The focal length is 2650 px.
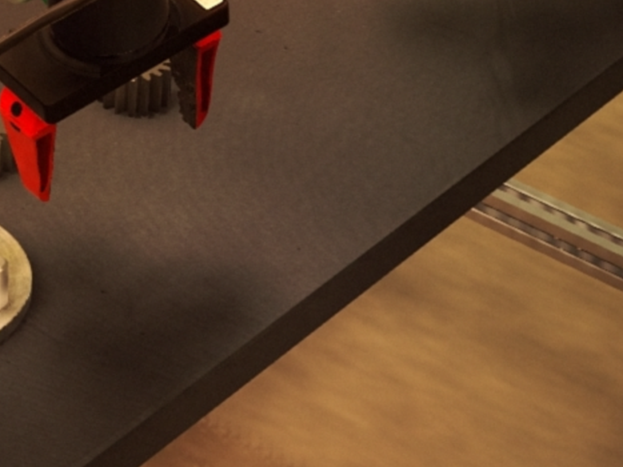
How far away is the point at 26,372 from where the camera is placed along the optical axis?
1.306 meters

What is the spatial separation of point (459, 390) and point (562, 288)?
228 mm

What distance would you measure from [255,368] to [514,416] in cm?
140.2

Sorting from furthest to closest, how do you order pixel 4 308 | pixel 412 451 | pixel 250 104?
pixel 412 451, pixel 250 104, pixel 4 308

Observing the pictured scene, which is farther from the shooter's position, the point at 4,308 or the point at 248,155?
the point at 248,155

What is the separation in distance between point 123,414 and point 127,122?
258 millimetres

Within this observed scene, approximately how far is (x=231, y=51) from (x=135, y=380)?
12.51 inches

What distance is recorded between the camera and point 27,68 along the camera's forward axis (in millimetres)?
1233

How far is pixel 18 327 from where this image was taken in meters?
1.335

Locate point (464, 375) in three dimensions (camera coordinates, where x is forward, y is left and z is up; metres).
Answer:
(2.788, -0.161, -0.149)

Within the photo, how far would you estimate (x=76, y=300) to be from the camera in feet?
4.453

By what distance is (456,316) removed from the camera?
2870mm

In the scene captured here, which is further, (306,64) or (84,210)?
(306,64)

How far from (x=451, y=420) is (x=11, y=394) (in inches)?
57.75

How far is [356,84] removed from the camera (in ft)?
5.086

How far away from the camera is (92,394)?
4.258ft

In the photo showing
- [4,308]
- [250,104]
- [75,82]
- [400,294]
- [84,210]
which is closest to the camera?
[75,82]

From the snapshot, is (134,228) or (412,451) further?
(412,451)

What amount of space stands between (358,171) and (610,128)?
1763 mm

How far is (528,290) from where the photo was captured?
2.922 m

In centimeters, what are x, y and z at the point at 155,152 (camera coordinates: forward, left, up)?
(147.4, 8.7, 4.5)

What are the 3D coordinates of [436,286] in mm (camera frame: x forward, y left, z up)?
(2913, -138, -58)

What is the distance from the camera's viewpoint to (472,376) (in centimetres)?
278.8
